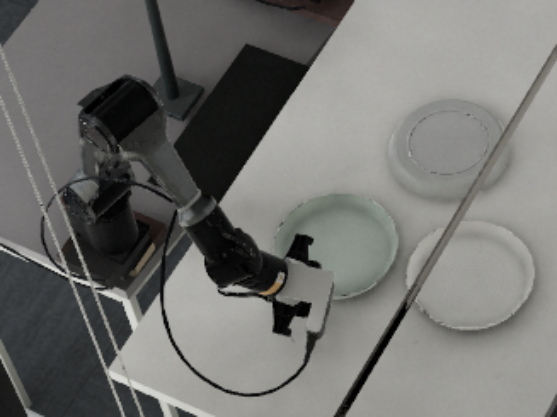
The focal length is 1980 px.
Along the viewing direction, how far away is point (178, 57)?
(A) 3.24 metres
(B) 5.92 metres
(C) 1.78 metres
(A) 3.24 metres

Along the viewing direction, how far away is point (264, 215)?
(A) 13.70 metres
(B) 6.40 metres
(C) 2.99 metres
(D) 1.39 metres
(C) 2.99 metres

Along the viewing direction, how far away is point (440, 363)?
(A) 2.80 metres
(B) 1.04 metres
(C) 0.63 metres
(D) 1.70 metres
(A) 2.80 metres

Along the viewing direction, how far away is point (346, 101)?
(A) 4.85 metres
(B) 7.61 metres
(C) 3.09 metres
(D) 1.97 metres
(C) 3.09 metres

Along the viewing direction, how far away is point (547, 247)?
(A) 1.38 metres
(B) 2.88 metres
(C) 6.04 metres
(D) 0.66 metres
(B) 2.88 metres

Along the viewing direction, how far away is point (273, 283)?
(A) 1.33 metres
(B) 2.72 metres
(B) 2.72 metres

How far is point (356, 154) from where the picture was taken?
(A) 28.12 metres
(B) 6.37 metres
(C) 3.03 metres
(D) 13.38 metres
(C) 3.03 metres

